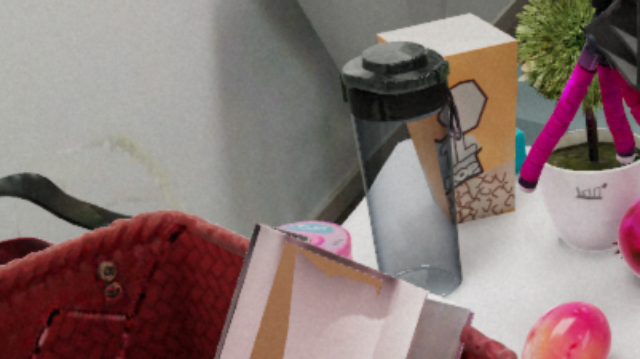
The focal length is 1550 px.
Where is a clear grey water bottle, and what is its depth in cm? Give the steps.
Position in the image: (385, 153)
Edge pixels: (367, 208), (454, 200)
Size in pixels = √((454 − 367)² + (208 − 200)²) = 87 px
Physical size ≈ 7.3 cm
Distance = focal length × physical size ÷ size in pixels = 1550 × 7.3 ÷ 87 = 130.1 cm
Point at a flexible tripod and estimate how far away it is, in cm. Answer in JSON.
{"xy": [530, 169], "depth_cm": 114.6}
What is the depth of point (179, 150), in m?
2.552
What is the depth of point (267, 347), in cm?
95.9
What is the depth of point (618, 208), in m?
1.326
